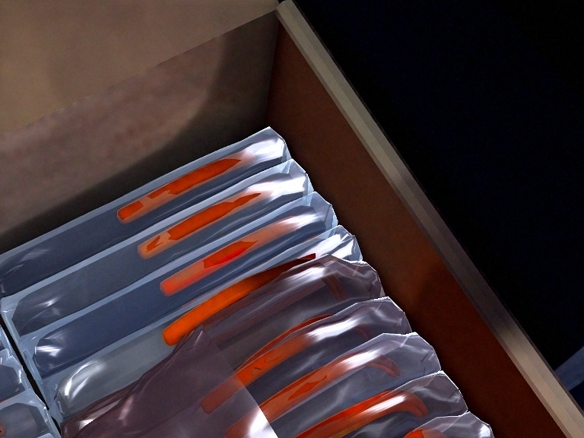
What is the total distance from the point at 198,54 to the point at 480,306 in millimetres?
154

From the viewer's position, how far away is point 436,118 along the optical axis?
1.125ft

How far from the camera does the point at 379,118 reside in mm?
383

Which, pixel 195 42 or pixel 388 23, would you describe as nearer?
pixel 388 23

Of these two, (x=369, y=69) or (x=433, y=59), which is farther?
(x=369, y=69)

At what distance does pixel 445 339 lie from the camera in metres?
0.380

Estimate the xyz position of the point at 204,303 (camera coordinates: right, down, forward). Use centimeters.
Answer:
(-3.6, 3.5, 36.9)

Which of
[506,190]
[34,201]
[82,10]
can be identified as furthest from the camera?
[34,201]

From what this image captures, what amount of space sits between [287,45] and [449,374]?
16.1 centimetres

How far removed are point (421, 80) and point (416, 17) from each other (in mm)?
26

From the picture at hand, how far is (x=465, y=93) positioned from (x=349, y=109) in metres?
0.056

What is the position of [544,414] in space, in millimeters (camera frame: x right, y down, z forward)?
(94, 72, 332)

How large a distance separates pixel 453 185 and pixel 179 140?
0.137 meters

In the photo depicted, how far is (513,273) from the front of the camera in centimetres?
34.4

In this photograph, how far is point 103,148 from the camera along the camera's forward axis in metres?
0.389

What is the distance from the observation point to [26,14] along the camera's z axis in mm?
352

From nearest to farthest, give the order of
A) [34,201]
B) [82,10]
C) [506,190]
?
[506,190], [82,10], [34,201]

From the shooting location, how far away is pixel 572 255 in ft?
1.002

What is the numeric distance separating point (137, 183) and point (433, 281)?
155 millimetres

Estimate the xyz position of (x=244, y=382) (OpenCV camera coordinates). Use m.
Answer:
(-0.019, 0.066, 0.357)

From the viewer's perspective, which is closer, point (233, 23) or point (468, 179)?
point (468, 179)

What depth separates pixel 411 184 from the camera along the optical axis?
1.136ft

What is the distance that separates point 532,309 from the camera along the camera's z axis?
344mm
